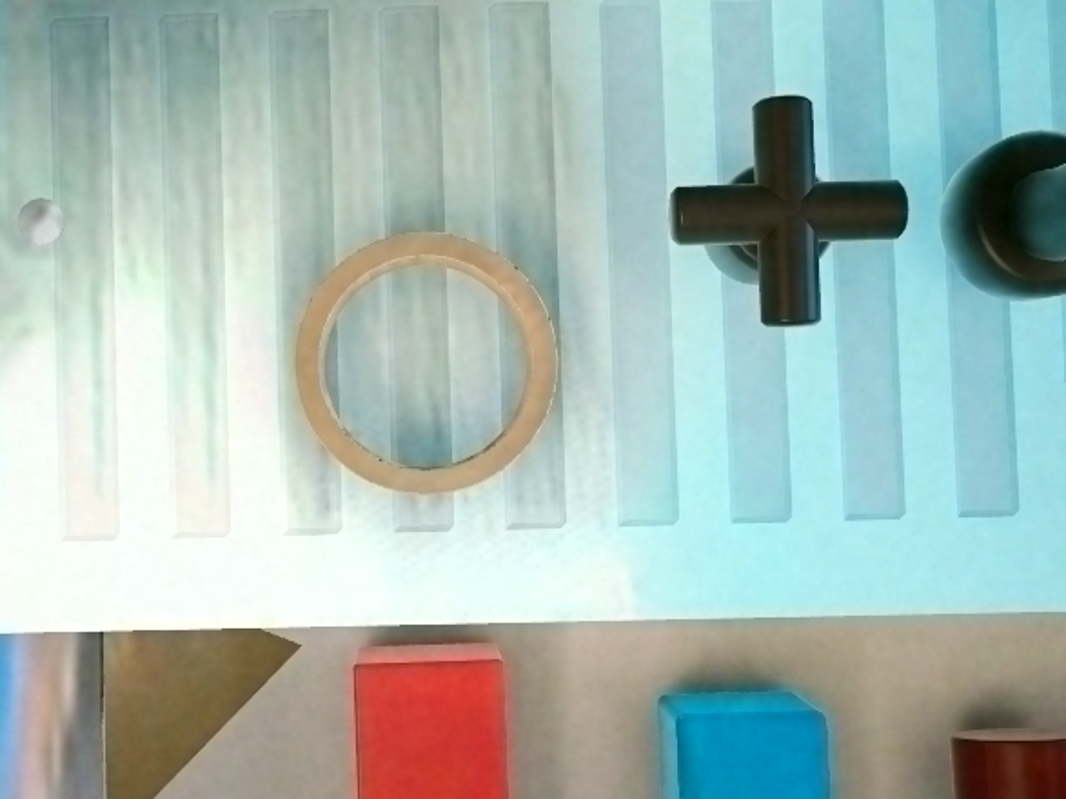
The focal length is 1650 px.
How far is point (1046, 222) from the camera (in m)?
0.24
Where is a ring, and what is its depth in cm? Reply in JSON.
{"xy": [509, 442], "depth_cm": 25.2}
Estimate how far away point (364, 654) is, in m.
0.34
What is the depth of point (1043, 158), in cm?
25.3
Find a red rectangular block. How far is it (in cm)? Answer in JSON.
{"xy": [434, 720], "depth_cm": 32.7}
